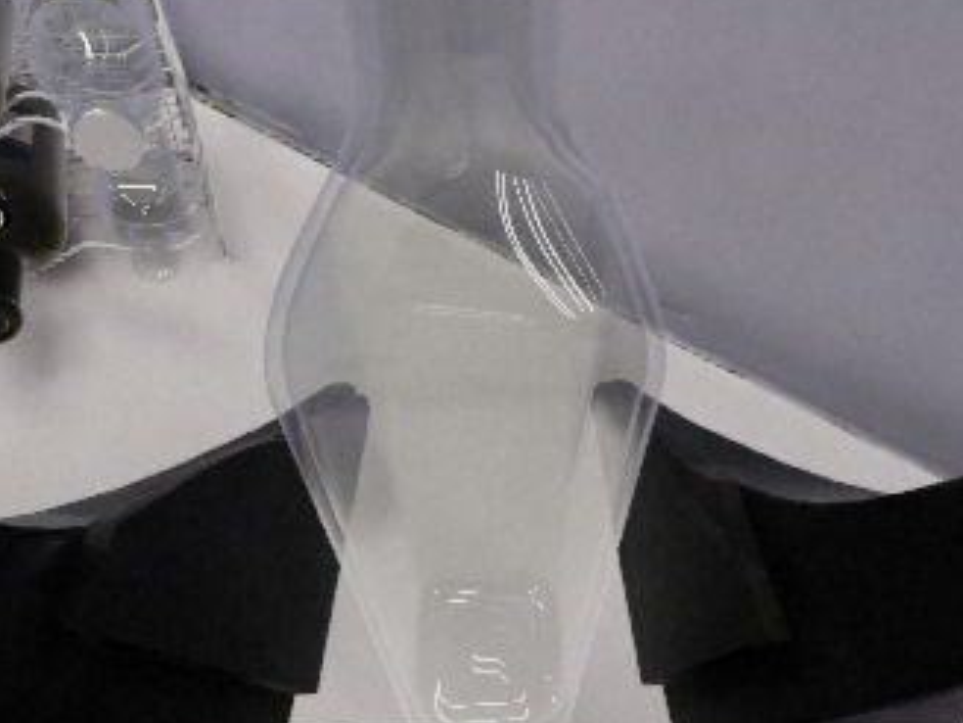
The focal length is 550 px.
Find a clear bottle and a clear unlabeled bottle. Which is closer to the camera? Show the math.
Clear bottle: pixel (68, 42), depth ~ 33.5 cm
Clear unlabeled bottle: pixel (456, 216), depth ~ 6.5 cm
Comparison: 6.5 < 33.5
Answer: clear unlabeled bottle
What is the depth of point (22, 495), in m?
0.308
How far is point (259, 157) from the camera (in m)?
0.608
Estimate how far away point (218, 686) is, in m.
0.079
